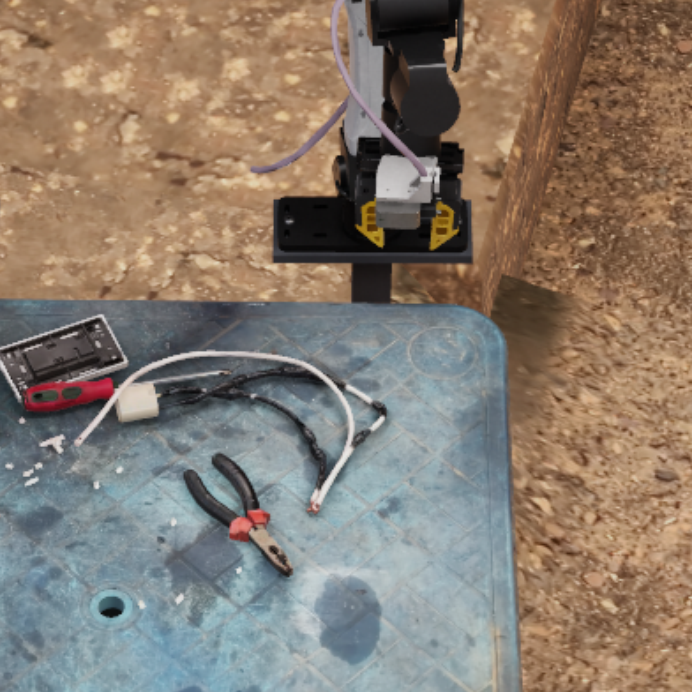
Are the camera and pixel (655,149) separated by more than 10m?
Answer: no
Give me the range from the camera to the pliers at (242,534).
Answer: 4.1m
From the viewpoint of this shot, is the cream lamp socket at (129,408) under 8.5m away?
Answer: yes
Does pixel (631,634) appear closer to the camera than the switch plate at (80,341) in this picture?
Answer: no
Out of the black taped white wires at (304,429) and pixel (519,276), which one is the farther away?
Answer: pixel (519,276)
